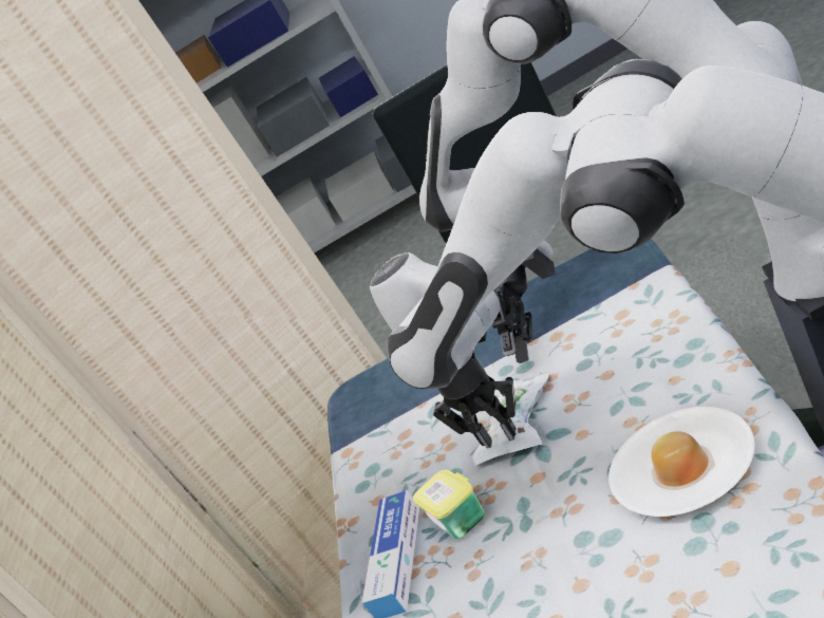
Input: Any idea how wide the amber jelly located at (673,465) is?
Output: 0.3 feet
